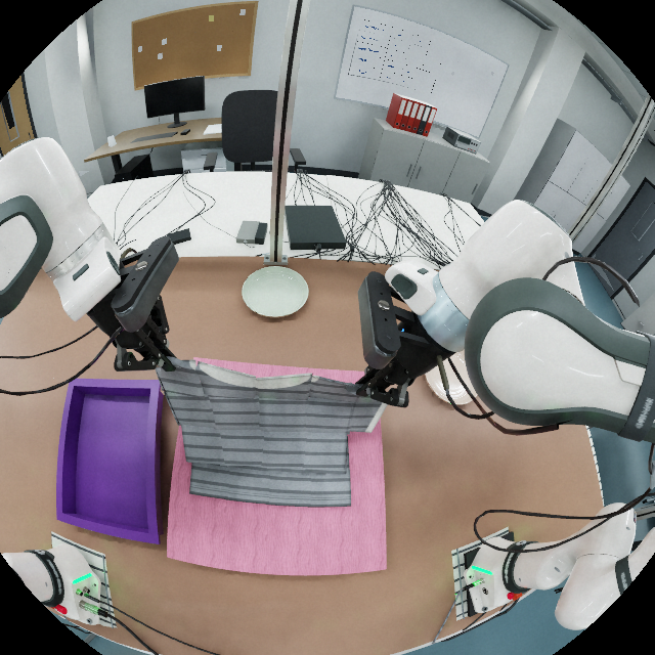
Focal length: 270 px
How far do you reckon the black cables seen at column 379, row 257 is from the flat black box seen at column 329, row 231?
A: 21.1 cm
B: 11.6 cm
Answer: A
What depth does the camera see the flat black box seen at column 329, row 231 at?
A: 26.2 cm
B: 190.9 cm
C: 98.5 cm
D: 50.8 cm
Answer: C
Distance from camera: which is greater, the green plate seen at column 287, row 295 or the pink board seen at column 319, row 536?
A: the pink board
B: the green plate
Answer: B
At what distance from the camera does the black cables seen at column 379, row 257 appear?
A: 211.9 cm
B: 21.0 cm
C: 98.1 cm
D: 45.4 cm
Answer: C
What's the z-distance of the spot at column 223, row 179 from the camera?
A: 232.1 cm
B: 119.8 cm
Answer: B
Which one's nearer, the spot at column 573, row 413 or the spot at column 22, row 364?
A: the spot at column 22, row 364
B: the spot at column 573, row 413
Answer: B
